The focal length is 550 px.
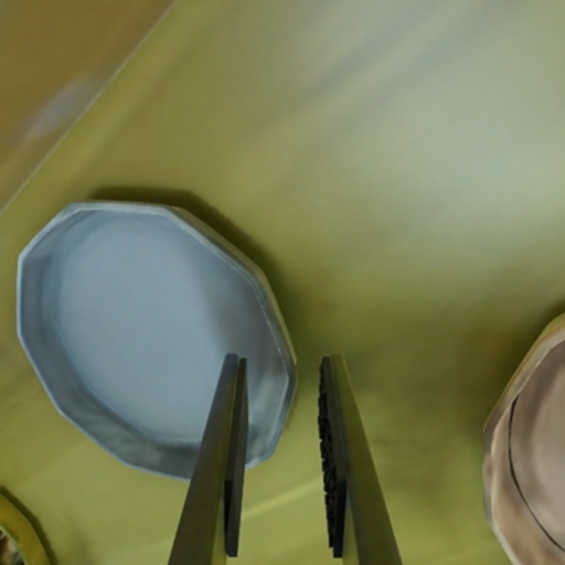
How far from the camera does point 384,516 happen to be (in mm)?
108

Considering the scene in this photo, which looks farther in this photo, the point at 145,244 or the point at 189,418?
the point at 189,418

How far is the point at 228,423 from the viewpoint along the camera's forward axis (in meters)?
0.14

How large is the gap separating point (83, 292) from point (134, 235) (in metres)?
0.04

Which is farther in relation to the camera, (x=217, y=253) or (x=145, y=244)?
(x=145, y=244)

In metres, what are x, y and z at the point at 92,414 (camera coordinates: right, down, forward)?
(-0.077, 0.053, 0.222)

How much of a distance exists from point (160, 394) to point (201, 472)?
9.8cm

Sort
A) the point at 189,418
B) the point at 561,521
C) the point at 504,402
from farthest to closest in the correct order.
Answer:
1. the point at 189,418
2. the point at 561,521
3. the point at 504,402

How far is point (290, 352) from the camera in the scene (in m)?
0.17

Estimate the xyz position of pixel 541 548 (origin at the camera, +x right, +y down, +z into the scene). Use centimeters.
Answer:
(8.3, 8.6, 17.7)

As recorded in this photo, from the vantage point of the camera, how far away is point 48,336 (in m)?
0.22

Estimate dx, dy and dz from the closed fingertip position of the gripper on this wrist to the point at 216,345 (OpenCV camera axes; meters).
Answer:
(-0.024, -0.010, 0.025)

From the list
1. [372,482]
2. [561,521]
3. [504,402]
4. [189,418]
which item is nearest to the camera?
[372,482]

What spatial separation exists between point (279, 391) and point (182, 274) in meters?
0.05

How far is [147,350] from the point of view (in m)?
0.20

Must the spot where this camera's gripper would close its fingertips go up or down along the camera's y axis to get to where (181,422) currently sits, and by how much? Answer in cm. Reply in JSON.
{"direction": "down", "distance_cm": 2.2}

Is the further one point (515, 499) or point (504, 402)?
point (515, 499)

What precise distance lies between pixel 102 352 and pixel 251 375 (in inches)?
2.49

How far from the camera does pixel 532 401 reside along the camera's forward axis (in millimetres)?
162

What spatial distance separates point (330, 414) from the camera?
5.43 inches

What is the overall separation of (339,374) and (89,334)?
0.11 metres

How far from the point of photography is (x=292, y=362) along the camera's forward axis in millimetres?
172

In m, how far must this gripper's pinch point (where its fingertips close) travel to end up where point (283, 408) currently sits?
0.01

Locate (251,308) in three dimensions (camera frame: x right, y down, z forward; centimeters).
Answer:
(-1.0, 0.9, 18.3)

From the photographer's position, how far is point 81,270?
0.20 metres

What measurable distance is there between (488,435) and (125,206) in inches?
4.92

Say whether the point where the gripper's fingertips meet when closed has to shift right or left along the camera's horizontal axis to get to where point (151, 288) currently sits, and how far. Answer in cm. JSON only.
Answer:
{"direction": "left", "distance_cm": 4.7}
